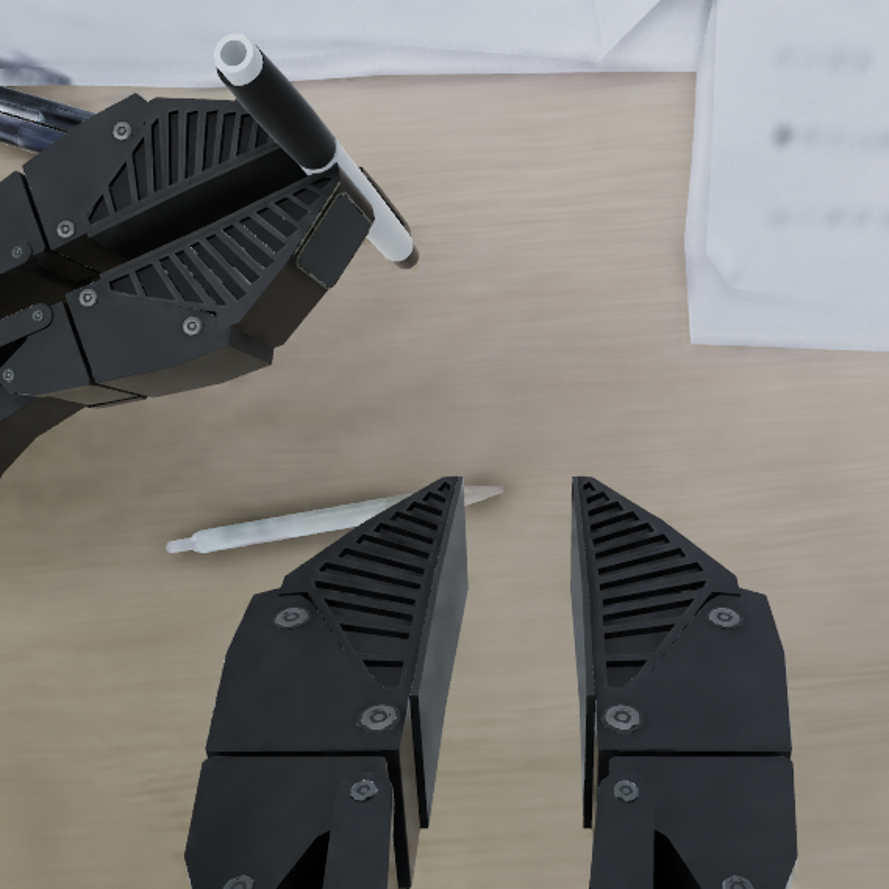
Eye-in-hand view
Operator: What is the Euclidean distance from the gripper fingertips to the black pen near (42, 110)? Tell me briefly.
Robot: 31.9 centimetres from the fingertips.
Operator: wrist view, how much up or down to line the jaws with the white pen barrel near (386, 225)? Answer in a sentence.
Robot: Moving 4.9 centimetres up aligns it.
Operator: relative position of the black grip sleeve wrt fingertips in gripper coords
Answer in a sentence.
Robot: The move is 5.1 centimetres to the left, 8.3 centimetres up and 2.7 centimetres forward.
Operator: In gripper terms, how much left/right and up/down until the tool tip points at pixel (467, 208)? Tell me briefly.
Robot: Roughly 2.6 centimetres to the left and 3.8 centimetres up.
Operator: What lateral offset do the fingertips have to make up to be aligned with the white pen barrel near (386, 225)? Answer in a sentence.
Robot: It comes to 4.0 centimetres to the left.
Operator: what sideways move puts the gripper in line with the pale grey-white pen near (303, 528)? Tell me briefly.
Robot: 8.9 centimetres to the left, more or less.
Operator: Fingertips to pixel (630, 485), what's the distance? Tell me briefly.
Robot: Estimated at 15.6 centimetres.
Operator: find the forward offset of the white pen barrel near (386, 225) from the fingertips along the gripper's pointing direction
Tell me briefly.
Robot: Close to 9.3 centimetres.
